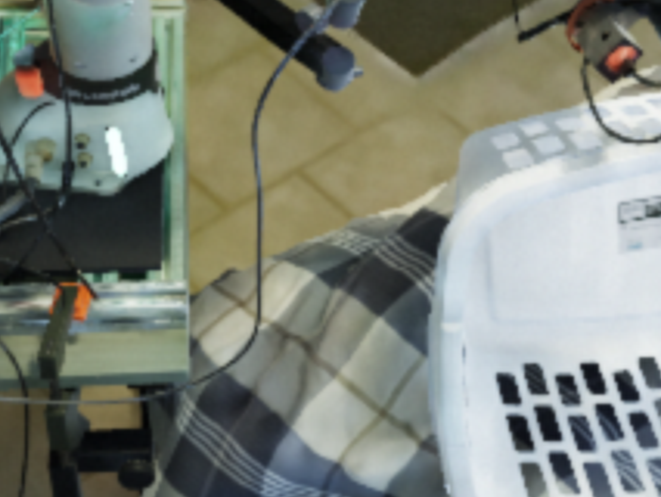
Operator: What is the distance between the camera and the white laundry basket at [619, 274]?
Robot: approx. 5.6 ft
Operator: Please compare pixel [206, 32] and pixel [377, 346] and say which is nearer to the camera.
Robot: pixel [377, 346]
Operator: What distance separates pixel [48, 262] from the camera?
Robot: approx. 5.8 ft
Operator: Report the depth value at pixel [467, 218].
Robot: approx. 4.5 ft
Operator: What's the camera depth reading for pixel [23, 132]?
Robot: approx. 5.9 ft
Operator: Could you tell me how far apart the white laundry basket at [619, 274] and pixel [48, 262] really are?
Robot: approx. 2.0 ft
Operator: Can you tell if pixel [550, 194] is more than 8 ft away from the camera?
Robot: nope
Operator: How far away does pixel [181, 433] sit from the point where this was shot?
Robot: approx. 6.3 ft
